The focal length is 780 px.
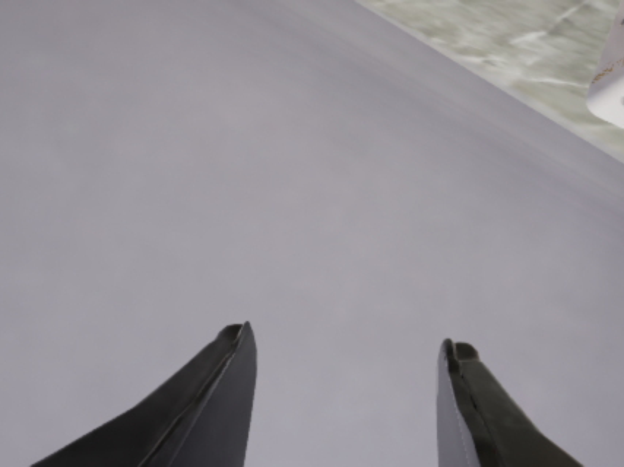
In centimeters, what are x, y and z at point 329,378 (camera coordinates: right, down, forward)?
(1.2, 9.9, 53.1)

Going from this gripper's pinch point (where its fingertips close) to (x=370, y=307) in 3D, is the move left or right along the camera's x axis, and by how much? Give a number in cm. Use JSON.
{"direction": "right", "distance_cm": 3.6}

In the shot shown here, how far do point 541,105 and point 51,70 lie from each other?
0.316 metres

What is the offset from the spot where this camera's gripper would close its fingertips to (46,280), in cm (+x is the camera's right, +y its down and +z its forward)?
(-16.1, 1.3, 32.8)

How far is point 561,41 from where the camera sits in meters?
0.432

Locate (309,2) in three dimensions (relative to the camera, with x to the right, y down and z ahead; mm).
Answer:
(-2, -157, 528)

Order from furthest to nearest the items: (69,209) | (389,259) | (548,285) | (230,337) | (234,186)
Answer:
(548,285)
(389,259)
(234,186)
(69,209)
(230,337)

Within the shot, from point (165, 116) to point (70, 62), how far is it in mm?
64

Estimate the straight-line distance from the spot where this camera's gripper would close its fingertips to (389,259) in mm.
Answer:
415

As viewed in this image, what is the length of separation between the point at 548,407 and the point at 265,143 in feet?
0.988

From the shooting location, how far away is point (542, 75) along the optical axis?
0.482m

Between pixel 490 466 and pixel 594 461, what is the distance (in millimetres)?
584

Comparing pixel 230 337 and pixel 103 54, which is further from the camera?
pixel 103 54

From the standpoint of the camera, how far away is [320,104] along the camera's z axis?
53.0 centimetres

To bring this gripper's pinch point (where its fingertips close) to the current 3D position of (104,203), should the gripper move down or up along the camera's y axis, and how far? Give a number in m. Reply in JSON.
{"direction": "up", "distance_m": 0.033}

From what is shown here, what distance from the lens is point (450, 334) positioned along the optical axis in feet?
1.857

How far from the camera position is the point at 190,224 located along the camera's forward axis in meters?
0.496

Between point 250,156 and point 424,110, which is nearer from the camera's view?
point 250,156

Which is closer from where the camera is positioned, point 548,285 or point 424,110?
point 424,110

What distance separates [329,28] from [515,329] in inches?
10.29

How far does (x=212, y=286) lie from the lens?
501 millimetres

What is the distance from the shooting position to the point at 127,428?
96 millimetres

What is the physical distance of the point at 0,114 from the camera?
45.5 cm

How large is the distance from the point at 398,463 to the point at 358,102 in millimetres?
256

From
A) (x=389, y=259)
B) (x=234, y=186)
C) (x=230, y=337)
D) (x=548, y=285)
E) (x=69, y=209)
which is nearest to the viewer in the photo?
(x=230, y=337)

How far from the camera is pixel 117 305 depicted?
47.9 cm

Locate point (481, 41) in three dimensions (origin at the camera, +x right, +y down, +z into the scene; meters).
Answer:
(0.103, -0.117, 0.472)
